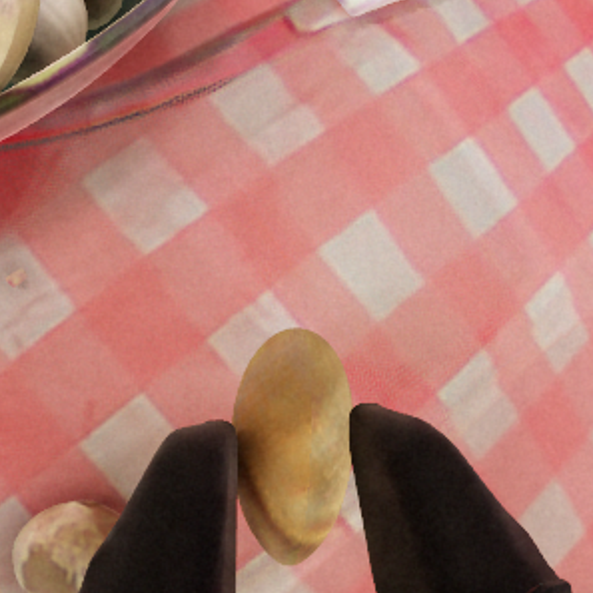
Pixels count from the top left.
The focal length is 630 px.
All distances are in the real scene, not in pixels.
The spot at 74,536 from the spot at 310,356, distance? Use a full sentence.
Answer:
As the crow flies, the spot at 74,536 to the spot at 310,356 is 12.2 centimeters.
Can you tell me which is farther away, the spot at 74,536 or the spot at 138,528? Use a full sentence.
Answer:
Checking the spot at 74,536 against the spot at 138,528, the farther from the camera turns out to be the spot at 74,536.
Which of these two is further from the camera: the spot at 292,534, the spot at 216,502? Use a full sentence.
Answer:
Of the spot at 292,534 and the spot at 216,502, the one farther from the camera is the spot at 292,534.
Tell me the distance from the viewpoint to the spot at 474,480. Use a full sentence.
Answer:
The spot at 474,480 lies at roughly 6.8 centimeters from the camera.
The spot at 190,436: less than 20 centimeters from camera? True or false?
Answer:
True.
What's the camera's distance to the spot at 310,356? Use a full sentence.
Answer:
The camera sees the spot at 310,356 at a depth of 9.9 centimeters.
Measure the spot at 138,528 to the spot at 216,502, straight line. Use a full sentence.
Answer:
As the crow flies, the spot at 138,528 to the spot at 216,502 is 0.9 centimeters.
